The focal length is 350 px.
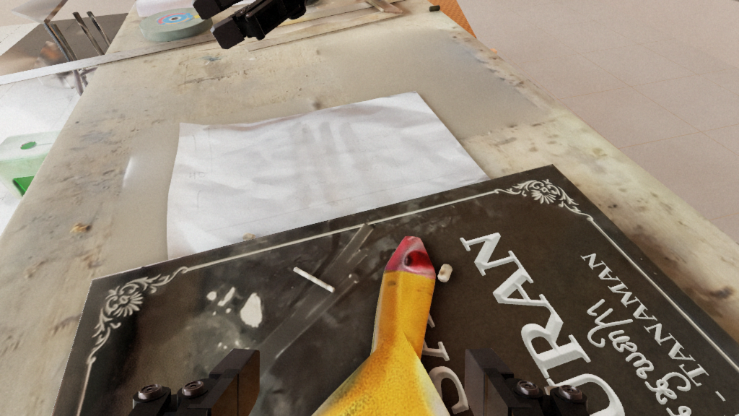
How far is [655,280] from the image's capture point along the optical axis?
248 millimetres

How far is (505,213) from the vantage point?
0.297m

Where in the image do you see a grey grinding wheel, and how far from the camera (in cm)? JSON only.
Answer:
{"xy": [166, 24], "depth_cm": 64.9}

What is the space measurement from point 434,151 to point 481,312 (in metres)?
0.199

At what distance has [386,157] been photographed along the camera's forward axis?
381 mm

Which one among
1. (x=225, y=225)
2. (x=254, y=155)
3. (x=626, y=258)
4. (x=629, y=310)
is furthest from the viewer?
(x=254, y=155)

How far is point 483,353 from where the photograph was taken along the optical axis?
110 millimetres

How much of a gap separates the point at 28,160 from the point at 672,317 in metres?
1.771

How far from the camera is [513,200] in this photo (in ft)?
1.006

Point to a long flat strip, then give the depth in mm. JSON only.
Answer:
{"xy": [262, 43], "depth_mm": 607}

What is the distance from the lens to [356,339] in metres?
0.227

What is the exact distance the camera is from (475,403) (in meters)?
0.106

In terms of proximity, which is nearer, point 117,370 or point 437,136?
point 117,370

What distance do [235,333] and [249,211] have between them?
0.424 feet

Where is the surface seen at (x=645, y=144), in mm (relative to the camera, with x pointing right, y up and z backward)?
(1216, 281, -1541)

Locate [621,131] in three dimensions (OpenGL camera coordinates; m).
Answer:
(1.162, 0.354, -1.612)

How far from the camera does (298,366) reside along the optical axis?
21.7 centimetres

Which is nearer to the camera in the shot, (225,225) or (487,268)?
(487,268)

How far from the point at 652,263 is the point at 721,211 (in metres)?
1.460
